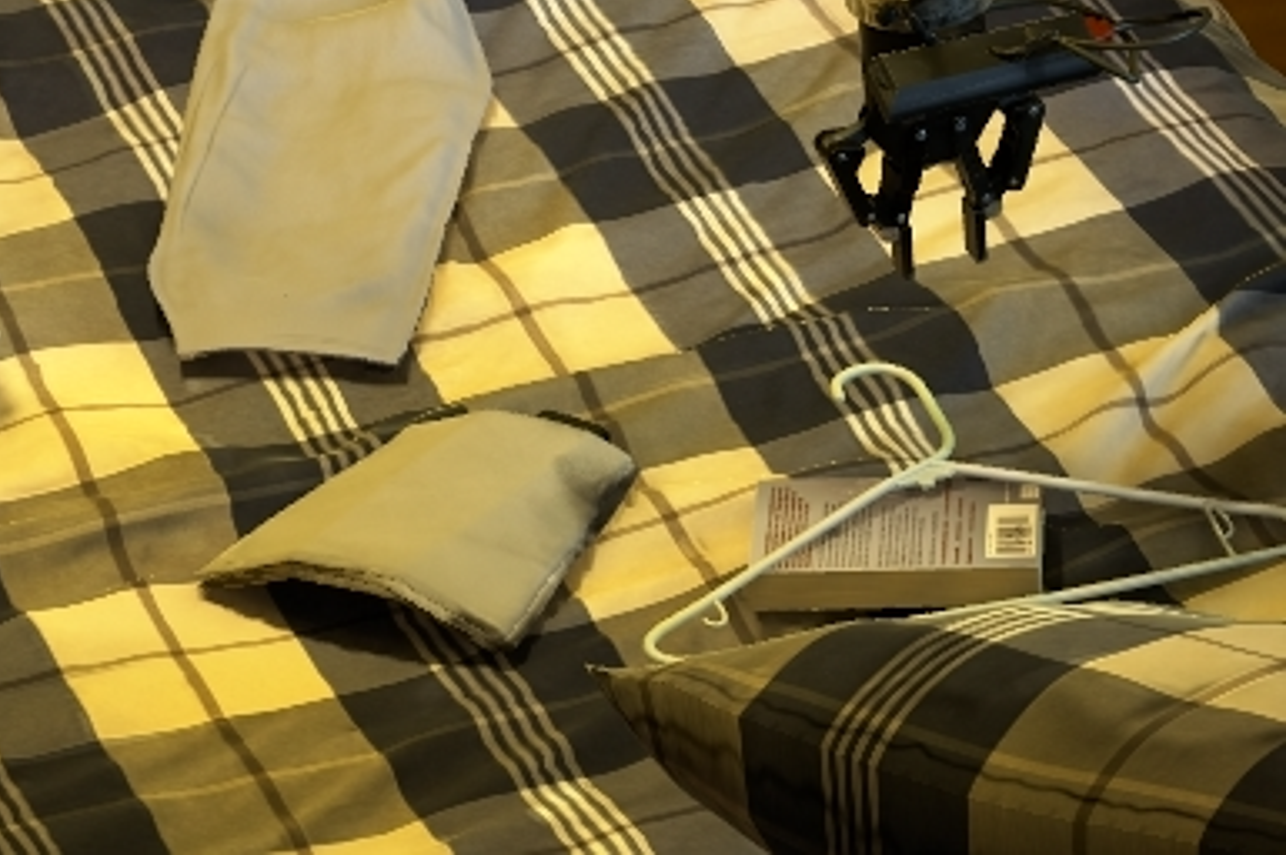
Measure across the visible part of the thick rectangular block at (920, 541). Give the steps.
Physical size ≈ 13.9 cm
Edge pixels: (805, 544), (1041, 539)
Size in the image = √((1041 - 805)² + (544 - 539)²) = 236 px
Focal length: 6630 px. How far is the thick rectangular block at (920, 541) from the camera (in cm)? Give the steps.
Distance from the camera = focal length × physical size / size in the image = 6630 × 13.9 / 236 = 390.5 cm
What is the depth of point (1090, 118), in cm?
438.4
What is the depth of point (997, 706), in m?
3.33
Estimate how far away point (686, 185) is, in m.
4.37
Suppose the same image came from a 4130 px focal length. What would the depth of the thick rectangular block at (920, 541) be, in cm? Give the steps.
Distance from the camera = focal length × physical size / size in the image = 4130 × 13.9 / 236 = 243.2 cm
